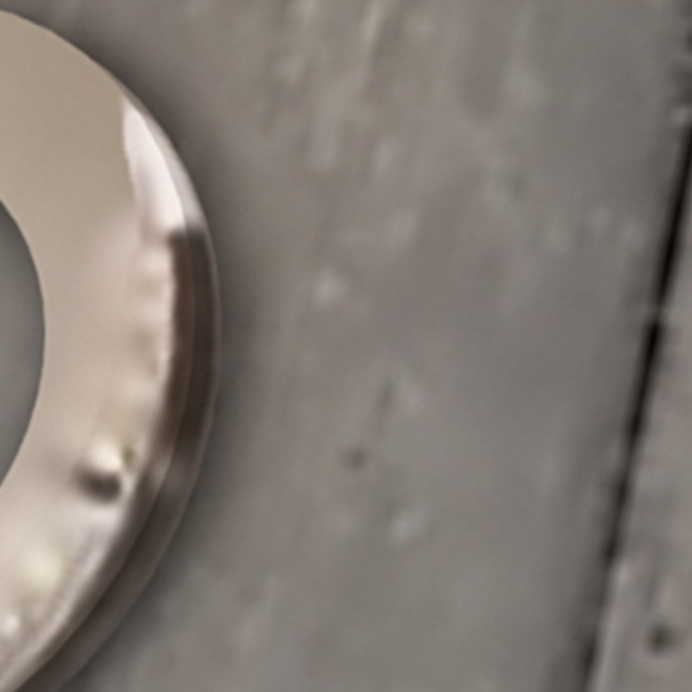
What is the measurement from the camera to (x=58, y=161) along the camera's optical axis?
379 mm

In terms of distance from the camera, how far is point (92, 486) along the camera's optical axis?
0.36 m

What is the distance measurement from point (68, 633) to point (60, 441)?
0.078 feet

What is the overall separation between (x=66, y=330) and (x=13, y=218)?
18 millimetres

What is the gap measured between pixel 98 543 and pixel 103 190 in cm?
4.5

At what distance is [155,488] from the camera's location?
35.9 cm

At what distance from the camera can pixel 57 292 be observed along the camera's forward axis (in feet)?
1.23

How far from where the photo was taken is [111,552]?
359 millimetres

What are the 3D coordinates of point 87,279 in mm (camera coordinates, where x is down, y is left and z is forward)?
(-8, 32, 372)

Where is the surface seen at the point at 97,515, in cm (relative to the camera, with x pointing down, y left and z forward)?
(2.0, 3.0, 36.1)

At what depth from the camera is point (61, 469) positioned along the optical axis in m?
0.36

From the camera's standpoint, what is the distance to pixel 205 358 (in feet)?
1.20

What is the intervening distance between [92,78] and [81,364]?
38 mm

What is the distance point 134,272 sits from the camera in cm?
36.9

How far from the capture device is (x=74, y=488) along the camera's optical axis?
1.193 ft

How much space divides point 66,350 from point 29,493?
0.060 feet

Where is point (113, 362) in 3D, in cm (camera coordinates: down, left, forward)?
(0.2, 2.8, 36.7)
